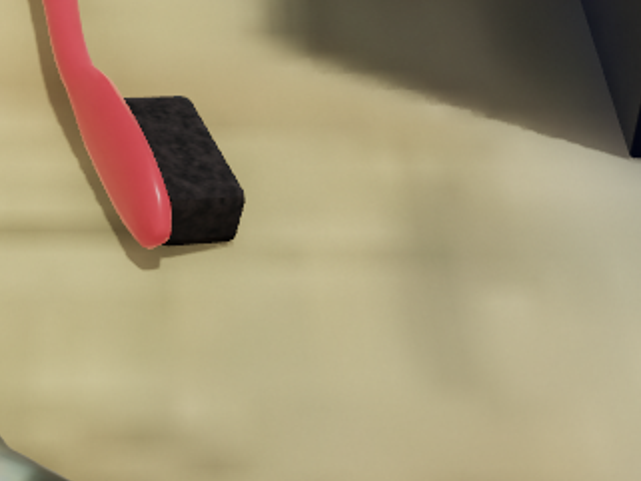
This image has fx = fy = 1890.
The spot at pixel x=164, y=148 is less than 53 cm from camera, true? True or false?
true

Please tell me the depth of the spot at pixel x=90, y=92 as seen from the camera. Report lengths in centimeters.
27.1 cm

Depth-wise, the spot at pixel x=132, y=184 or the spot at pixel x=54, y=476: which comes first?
the spot at pixel x=54, y=476

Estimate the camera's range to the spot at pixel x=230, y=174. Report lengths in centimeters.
26.2 cm

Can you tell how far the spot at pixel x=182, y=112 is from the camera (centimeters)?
27.2 cm

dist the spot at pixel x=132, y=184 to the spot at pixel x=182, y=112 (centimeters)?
1.8 cm

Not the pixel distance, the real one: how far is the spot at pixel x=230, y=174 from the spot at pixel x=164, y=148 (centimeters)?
1.0 cm

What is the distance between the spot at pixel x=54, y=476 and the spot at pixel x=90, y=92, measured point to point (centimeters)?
7.6 cm

